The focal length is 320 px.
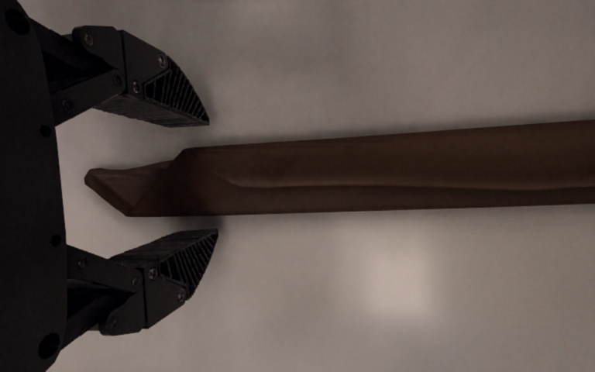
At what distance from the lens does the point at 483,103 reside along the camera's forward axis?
7.06 inches

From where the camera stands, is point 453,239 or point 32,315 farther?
point 453,239

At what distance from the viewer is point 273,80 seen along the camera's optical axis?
7.79 inches

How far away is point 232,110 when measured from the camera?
0.20m

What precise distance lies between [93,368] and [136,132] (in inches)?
6.76

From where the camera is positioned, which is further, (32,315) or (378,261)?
(378,261)

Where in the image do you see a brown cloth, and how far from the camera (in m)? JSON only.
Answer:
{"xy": [524, 161], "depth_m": 0.155}

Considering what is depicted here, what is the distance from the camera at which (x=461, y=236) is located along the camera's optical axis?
18.5cm

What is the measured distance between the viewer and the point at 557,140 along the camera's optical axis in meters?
0.15

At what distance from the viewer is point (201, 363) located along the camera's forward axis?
21.5cm

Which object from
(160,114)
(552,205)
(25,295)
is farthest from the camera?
(552,205)

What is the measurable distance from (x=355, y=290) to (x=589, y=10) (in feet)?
0.65

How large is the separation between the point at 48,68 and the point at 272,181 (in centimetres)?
10.8

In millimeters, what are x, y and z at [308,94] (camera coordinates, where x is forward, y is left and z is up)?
(195, -7, 56)

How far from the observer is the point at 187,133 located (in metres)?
0.21

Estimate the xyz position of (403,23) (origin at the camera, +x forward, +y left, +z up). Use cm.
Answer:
(18.4, -6.1, 9.3)

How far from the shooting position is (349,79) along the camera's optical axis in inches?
7.50

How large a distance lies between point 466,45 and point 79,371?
13.15 inches
